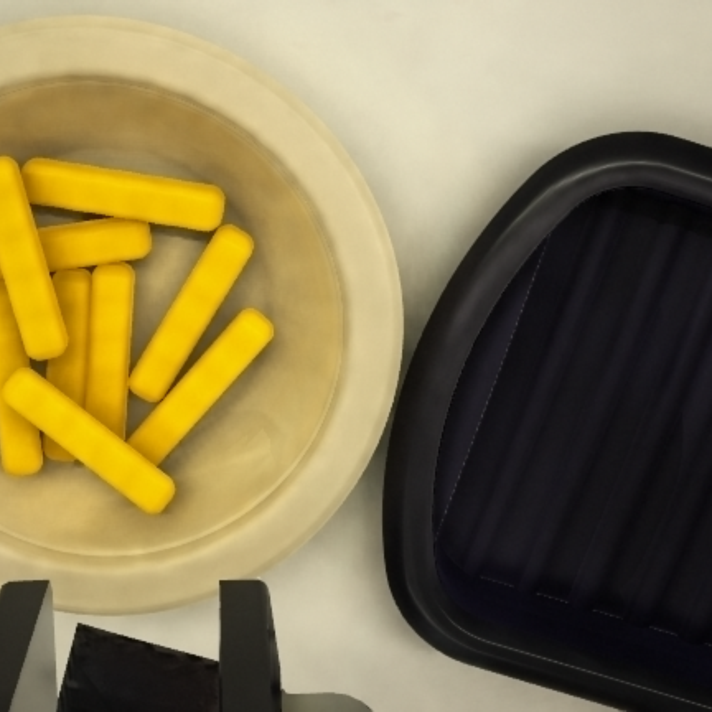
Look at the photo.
sideways offset of point (58, 231) from fingertips: 34 mm left.
end effector lateral offset to the yellow potato fry @ (20, 279): 43 mm left.
point (511, 673) separation from fingertips: 193 mm.
point (450, 640) left-right relation to gripper: Right.
